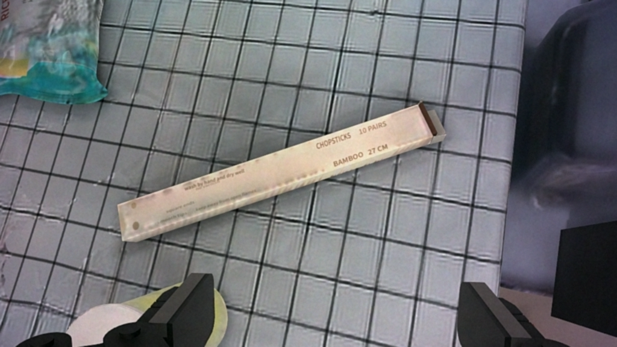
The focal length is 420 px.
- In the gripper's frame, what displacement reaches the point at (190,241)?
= 14.9 cm left, then 7.0 cm down, then 26.6 cm forward
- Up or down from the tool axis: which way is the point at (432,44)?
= up
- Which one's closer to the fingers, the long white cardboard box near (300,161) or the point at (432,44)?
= long white cardboard box near (300,161)
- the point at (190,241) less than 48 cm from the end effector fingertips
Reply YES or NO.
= YES
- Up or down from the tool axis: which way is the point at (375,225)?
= down
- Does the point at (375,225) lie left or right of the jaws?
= right
